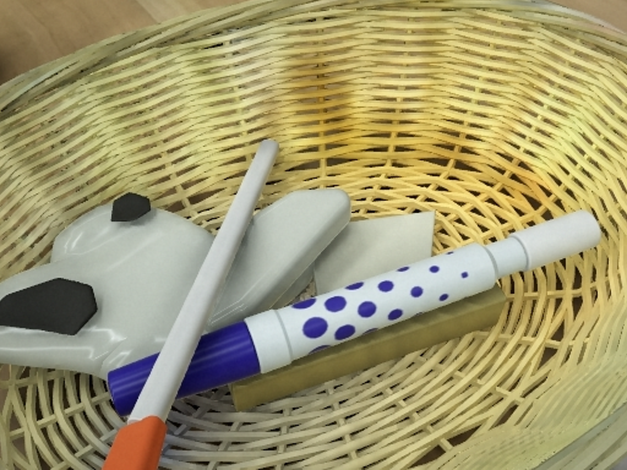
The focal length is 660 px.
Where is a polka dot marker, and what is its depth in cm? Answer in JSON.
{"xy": [385, 291], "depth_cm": 17.8}
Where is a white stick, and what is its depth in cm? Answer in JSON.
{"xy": [169, 364], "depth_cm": 14.9}
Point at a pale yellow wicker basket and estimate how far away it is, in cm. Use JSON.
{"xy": [592, 405], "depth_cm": 15.5}
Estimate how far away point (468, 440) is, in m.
0.18
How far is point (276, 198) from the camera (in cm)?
23.7
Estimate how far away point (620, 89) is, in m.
0.20
